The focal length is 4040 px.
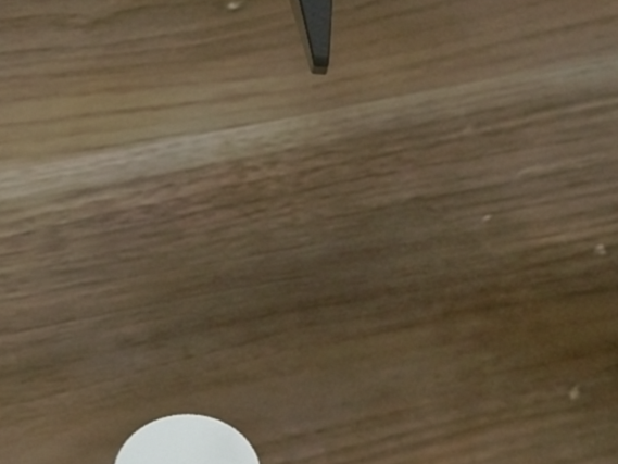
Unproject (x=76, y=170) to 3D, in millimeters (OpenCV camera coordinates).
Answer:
(-67, -18, 1163)

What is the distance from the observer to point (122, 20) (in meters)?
1.196

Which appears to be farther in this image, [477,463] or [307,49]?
[477,463]

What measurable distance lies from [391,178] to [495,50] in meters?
0.057

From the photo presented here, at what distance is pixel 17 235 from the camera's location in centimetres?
114.9

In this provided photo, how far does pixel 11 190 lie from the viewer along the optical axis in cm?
115.8

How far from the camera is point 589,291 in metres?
1.140

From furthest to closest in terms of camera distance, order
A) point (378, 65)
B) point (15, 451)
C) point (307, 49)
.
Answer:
point (378, 65)
point (15, 451)
point (307, 49)

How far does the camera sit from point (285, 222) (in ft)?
3.783

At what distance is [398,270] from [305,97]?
0.221 feet

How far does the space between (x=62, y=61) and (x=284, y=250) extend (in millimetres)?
94

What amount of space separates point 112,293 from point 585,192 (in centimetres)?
14.0

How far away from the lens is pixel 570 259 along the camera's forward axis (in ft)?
3.764

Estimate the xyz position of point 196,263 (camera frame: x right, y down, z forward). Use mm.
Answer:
(-32, 9, 1144)

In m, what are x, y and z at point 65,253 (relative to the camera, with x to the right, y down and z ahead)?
(-0.069, 0.006, 1.145)

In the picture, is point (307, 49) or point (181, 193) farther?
point (181, 193)

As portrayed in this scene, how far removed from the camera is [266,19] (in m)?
1.197

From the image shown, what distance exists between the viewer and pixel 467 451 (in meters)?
1.108

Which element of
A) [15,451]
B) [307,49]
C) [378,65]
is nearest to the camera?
[307,49]

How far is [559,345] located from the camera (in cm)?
112.9

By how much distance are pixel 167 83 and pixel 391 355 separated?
0.380ft

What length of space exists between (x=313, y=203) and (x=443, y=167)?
0.040 meters

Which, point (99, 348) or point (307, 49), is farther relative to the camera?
point (99, 348)
